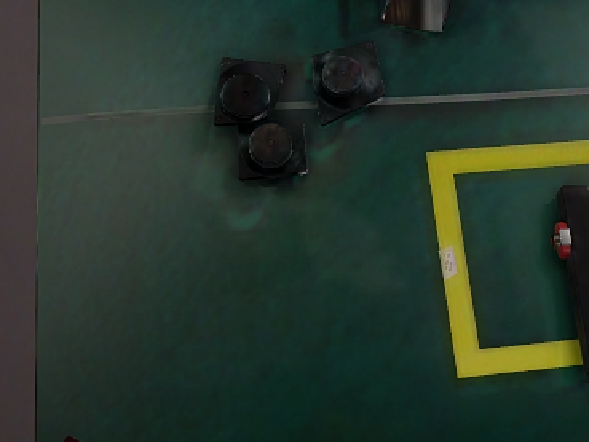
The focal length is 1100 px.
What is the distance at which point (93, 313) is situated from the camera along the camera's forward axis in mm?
897

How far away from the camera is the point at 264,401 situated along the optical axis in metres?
0.87

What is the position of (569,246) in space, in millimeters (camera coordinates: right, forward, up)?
(224, 887, -21)

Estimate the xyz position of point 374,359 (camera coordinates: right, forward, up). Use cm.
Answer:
(6.4, 88.3, -11.2)

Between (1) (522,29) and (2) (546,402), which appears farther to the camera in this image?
(1) (522,29)

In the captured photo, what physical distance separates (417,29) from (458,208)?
17.0cm

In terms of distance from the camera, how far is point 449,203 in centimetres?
92.3

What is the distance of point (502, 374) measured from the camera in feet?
2.88

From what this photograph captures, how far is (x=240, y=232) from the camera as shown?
917 millimetres

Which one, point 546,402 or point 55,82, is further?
point 55,82

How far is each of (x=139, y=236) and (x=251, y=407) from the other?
0.558ft

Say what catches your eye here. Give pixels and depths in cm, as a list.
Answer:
- black knob (257, 150): 90.4 cm
- black bar (581, 241): 88.6 cm

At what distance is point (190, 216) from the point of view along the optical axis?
36.30 inches

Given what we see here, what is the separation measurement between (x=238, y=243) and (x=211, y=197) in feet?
0.15

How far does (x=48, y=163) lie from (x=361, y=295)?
287 millimetres

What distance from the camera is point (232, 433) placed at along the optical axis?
86.6cm

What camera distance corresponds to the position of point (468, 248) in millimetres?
911
